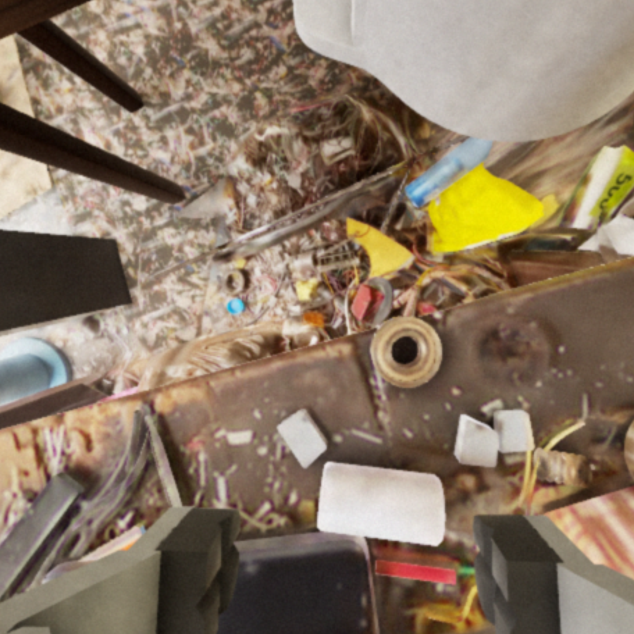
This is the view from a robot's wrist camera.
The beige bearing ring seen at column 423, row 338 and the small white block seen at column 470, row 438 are 5.3cm apart.
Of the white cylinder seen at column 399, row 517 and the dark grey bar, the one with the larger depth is the dark grey bar.
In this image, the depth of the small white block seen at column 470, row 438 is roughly 16.8cm.
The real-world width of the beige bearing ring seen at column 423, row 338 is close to 3.6cm.
